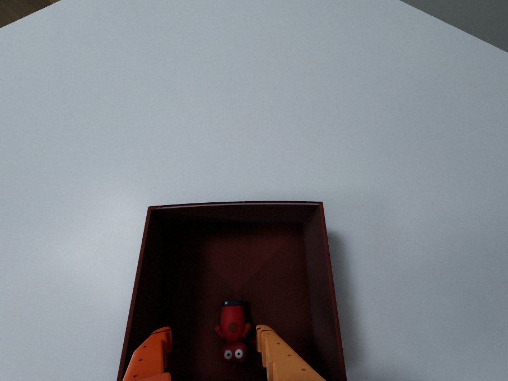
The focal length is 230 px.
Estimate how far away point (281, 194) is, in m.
0.211
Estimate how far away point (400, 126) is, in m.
0.242
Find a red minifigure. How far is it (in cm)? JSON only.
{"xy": [234, 324], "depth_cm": 15.7}
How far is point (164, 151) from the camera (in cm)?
22.7
